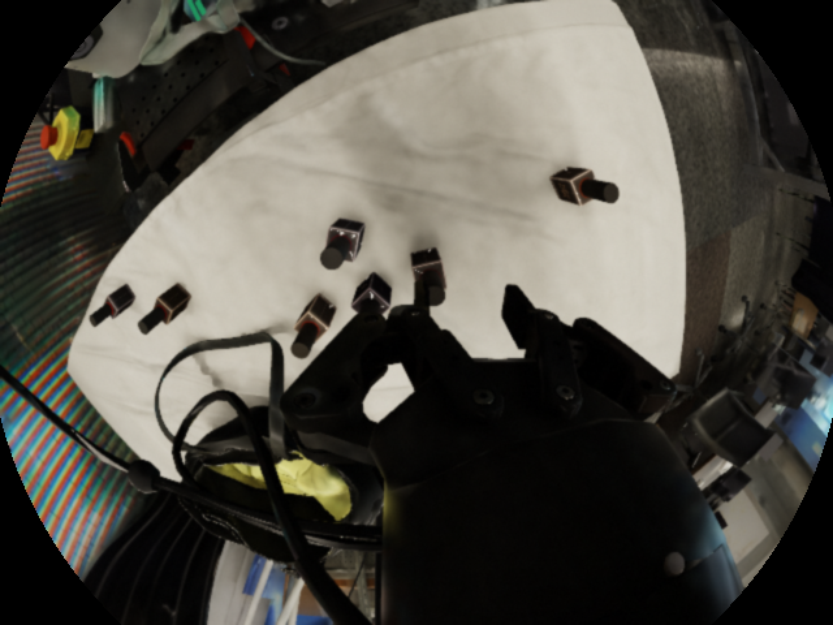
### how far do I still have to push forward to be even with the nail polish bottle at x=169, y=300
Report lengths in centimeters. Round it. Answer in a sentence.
For the fingertips to be even with the nail polish bottle at x=169, y=300, the arm must advance 8 cm.

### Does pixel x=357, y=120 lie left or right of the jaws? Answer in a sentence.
Compared with the jaws, pixel x=357, y=120 is off to the left.

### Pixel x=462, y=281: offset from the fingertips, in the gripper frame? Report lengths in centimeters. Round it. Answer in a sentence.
Measured from the fingertips in the tool frame, pixel x=462, y=281 lies 2 cm to the right, 4 cm down and 12 cm forward.

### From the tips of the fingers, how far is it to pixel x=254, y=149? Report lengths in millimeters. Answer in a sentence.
Pixel x=254, y=149 is located 234 mm from the end effector's fingertips.

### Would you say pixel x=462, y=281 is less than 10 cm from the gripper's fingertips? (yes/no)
no

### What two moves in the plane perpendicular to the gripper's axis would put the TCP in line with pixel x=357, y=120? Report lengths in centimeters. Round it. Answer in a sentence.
The sideways and vertical offset from the gripper's axis to pixel x=357, y=120 is 8 cm to the left and 12 cm up.

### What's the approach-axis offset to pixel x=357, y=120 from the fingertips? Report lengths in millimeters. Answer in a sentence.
The forward offset of pixel x=357, y=120 from the gripper's fingertips along the tool axis is 118 mm.

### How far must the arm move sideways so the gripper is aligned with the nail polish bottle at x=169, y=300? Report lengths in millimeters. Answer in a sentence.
Centering the tool tip on the nail polish bottle at x=169, y=300 calls for a sideways translation of 309 mm to the left.

